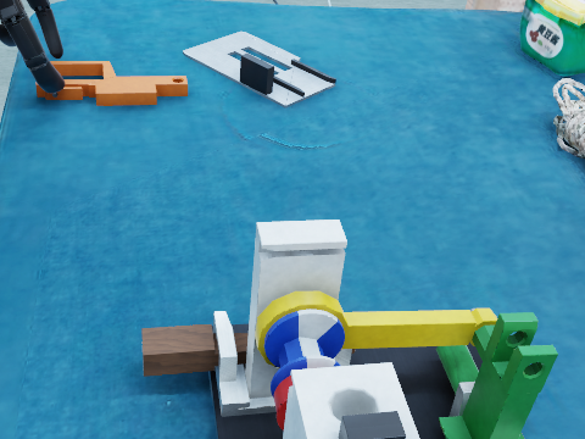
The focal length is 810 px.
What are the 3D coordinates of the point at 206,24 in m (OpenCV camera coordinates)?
(-0.090, -0.203, 0.852)

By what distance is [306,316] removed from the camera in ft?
1.239

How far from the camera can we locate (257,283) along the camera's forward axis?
0.384 metres

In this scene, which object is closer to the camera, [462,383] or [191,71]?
[462,383]

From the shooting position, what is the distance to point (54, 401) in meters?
0.434

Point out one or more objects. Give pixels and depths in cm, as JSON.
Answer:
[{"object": "connecting rod", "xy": [361, 334], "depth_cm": 39.7}, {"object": "needle plate", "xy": [301, 87], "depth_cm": 74.9}, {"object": "post", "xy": [300, 261], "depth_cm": 37.7}, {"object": "eccentric", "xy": [294, 334], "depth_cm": 38.3}, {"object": "green forked lever", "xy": [500, 383], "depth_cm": 38.0}, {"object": "feed bar", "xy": [170, 85], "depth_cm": 71.1}]

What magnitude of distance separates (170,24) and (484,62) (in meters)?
0.329

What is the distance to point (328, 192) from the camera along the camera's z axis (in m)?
0.618

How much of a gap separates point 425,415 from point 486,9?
2.288 feet

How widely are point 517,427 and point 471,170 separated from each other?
0.311 m

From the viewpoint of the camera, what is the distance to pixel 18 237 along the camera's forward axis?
54.3 centimetres

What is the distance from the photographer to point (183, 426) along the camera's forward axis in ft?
1.404

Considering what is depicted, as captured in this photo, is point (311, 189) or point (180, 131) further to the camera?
point (180, 131)

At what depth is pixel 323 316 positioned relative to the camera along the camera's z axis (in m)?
0.380

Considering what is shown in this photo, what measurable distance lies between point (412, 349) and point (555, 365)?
9.1cm

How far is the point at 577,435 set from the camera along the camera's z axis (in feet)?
1.455

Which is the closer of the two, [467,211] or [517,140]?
[467,211]

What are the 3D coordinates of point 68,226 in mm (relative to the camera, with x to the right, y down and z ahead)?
(-151, 5, 557)
